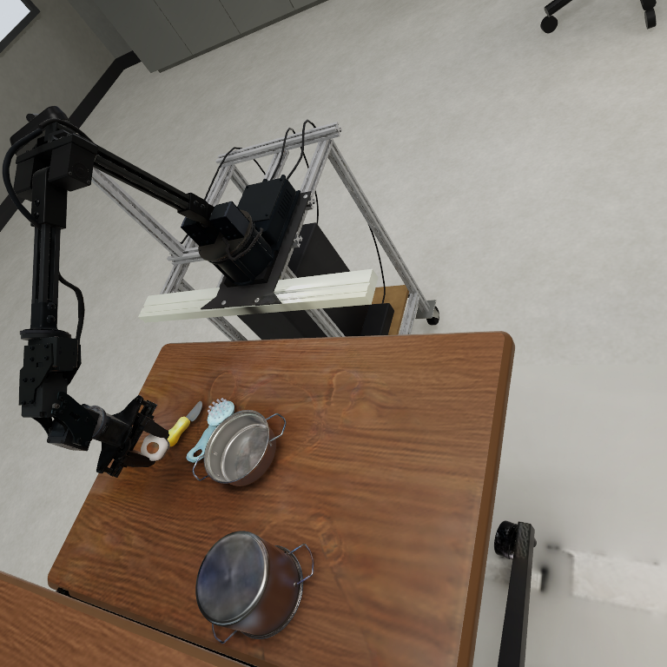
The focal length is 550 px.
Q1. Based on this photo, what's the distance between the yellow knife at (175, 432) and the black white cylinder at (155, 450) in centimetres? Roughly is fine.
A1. 10 cm

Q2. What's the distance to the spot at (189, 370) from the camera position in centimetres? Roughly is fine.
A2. 89 cm

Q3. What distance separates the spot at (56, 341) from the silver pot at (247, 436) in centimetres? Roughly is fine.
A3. 28 cm

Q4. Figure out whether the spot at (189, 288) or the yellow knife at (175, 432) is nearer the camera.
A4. The yellow knife at (175, 432)

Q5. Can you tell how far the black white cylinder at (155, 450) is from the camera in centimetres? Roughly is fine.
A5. 70 cm

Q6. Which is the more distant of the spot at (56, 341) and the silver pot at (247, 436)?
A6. The silver pot at (247, 436)

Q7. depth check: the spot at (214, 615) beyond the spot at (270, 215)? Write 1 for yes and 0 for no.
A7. 0

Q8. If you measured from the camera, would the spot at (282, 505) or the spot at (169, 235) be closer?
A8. The spot at (282, 505)

